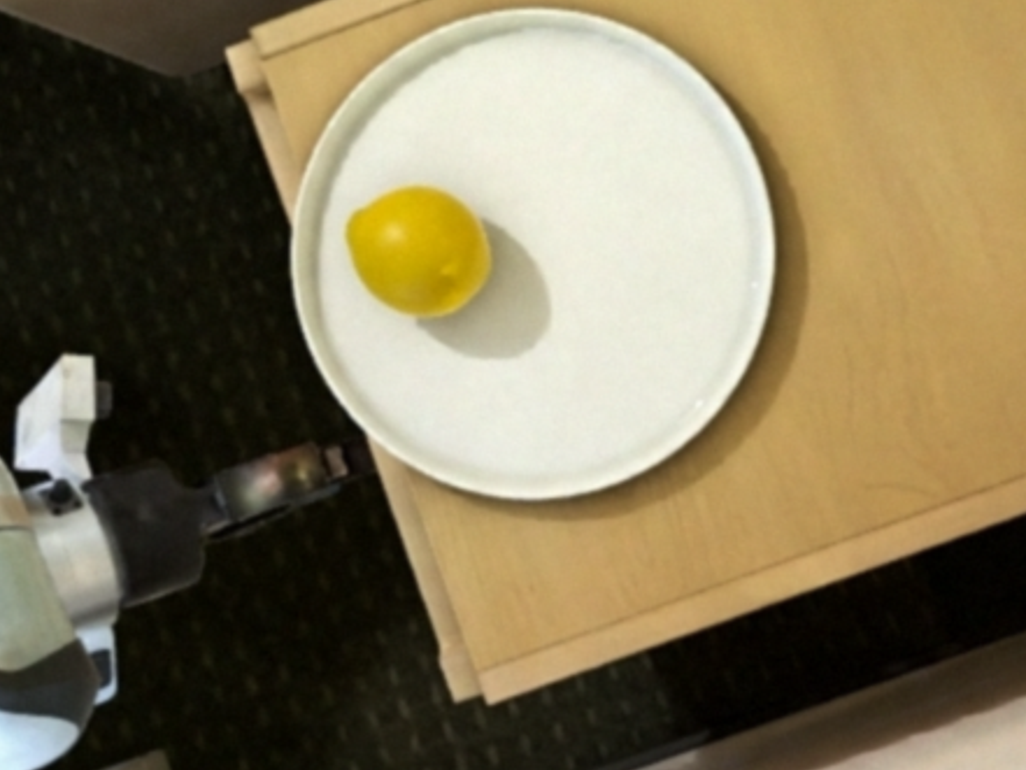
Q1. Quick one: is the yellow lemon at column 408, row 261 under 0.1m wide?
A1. yes

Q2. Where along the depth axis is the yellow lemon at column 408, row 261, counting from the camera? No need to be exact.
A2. 2.2m

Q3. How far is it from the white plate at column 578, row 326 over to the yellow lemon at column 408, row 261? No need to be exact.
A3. 0.1m

